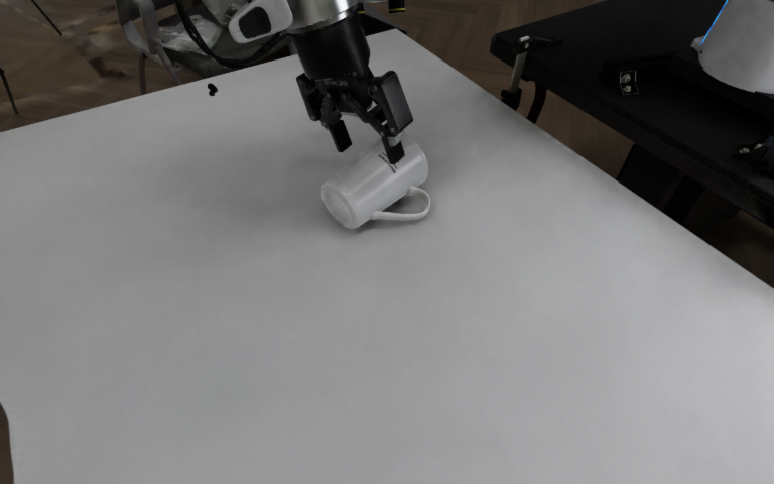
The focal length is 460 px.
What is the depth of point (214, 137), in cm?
74.3
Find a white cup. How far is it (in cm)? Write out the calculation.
Location: (363, 179)
Endpoints: (321, 188), (428, 173)
Size in the image = √((428 − 321)² + (188 − 173)²) = 108 px
Physical size ≈ 14.4 cm
Depth = focal length × physical size / size in the image = 460 × 14.4 / 108 = 61.3 cm
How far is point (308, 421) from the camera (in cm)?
43.7
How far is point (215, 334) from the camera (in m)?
0.500
